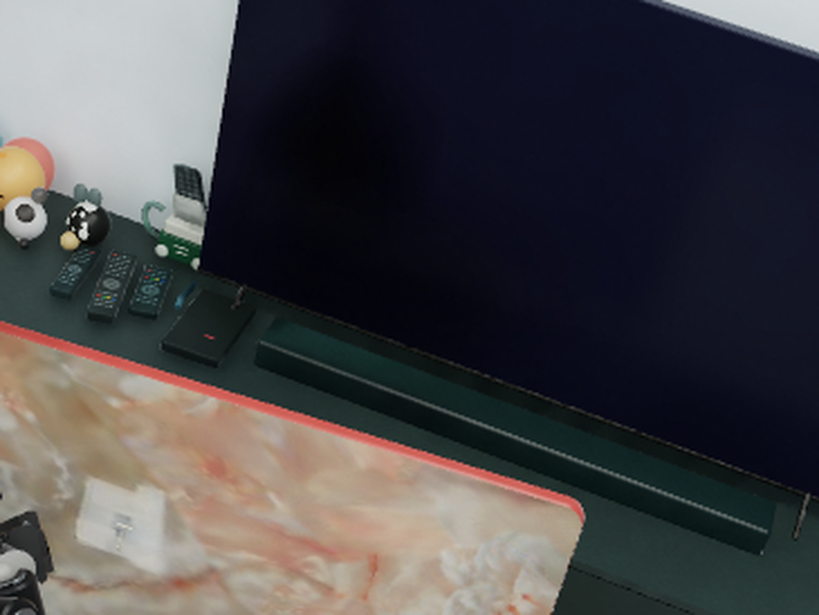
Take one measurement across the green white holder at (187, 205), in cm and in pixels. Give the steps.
True size: about 17.1 cm
Opposite edges: (167, 257), (181, 164)
Size in pixels = sqrt((181 - 167)^2 + (257 - 164)^2) = 94 px
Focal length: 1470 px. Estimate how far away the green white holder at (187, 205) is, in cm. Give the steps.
Depth = focal length * true size / size in pixels = 1470 * 17.1 / 94 = 267.4 cm
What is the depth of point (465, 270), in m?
2.384
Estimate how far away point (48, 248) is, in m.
2.576
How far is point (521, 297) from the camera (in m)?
2.378
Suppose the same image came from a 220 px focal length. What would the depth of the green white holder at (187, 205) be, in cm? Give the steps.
Depth = focal length * true size / size in pixels = 220 * 17.1 / 94 = 40.0 cm
